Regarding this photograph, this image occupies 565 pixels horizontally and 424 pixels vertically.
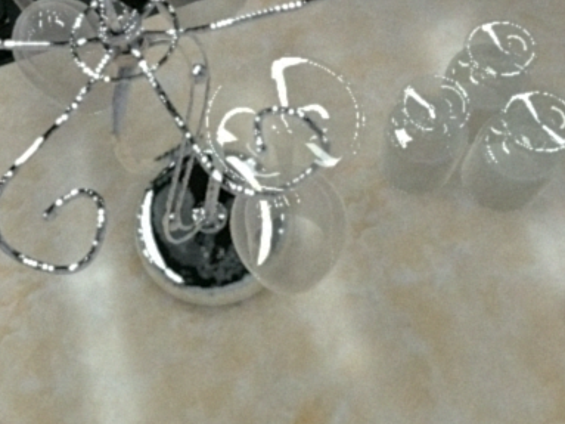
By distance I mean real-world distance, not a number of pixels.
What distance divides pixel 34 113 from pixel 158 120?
0.14 m

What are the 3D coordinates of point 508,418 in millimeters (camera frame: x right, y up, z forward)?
(173, -160, 561)

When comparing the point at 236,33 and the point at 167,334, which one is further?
the point at 236,33

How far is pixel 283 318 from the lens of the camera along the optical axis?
592mm

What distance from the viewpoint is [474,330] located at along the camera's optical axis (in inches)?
22.97

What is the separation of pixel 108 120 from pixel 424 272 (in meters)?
0.35

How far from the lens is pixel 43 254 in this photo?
620mm

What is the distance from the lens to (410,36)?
67.9cm

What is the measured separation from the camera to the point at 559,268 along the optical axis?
59.7 centimetres

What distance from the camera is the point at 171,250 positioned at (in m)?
0.59

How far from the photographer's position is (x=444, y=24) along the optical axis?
68.1 centimetres

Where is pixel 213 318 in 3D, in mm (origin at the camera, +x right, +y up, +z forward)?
(-65, -96, 594)

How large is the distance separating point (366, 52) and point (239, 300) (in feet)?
0.94

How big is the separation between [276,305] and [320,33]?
29.0 centimetres

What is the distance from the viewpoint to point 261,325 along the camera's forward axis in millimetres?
591
